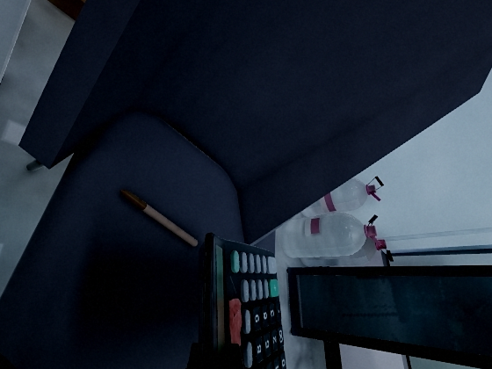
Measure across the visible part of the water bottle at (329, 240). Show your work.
True size ≈ 25.1 cm
Edges: (327, 213), (331, 256)
Size in the image = √((331 − 327)² + (256 − 213)²) = 43 px
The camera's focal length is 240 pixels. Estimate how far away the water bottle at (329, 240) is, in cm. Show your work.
Depth = focal length × true size ÷ size in the image = 240 × 25.1 ÷ 43 = 140.1 cm
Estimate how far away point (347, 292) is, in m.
1.294
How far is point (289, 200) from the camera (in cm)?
38.4
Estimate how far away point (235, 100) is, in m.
0.325
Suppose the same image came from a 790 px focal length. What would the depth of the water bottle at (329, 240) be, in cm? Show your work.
Depth = focal length × true size ÷ size in the image = 790 × 25.1 ÷ 43 = 461.1 cm
